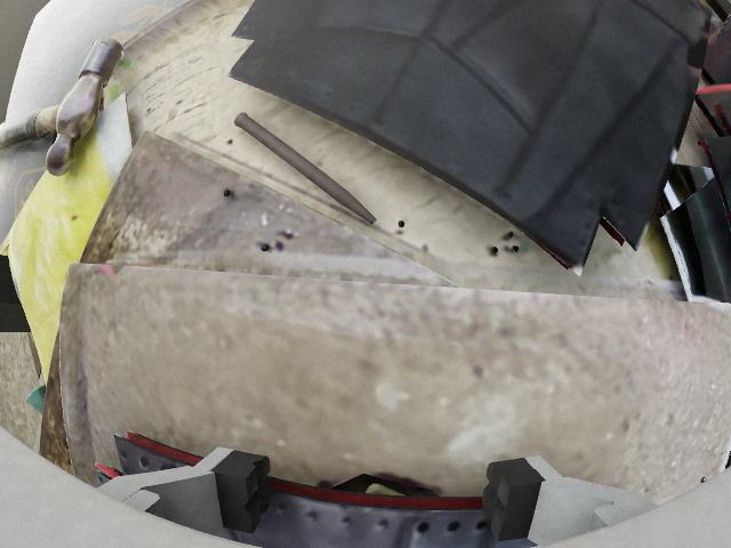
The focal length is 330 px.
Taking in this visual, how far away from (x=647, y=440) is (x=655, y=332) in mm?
46

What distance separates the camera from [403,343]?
9.8 cm

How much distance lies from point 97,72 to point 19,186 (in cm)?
12.2

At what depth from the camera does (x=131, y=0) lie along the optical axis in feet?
0.531

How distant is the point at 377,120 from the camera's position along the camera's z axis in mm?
116

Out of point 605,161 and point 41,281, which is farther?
point 41,281

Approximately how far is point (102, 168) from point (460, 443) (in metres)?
0.229

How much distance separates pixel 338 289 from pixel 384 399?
3.7 cm

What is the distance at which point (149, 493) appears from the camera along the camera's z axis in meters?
0.045

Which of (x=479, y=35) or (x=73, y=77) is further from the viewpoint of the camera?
(x=73, y=77)

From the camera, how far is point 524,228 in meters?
0.106

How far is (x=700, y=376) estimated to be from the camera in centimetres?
8.8

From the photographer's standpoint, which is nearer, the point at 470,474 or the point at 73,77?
the point at 470,474

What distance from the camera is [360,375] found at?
98 millimetres

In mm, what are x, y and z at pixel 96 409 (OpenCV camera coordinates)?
(-118, 59, 102)

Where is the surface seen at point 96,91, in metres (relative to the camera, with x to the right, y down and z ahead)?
(-0.168, -0.114, 0.135)

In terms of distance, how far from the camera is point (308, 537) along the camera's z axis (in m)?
0.075
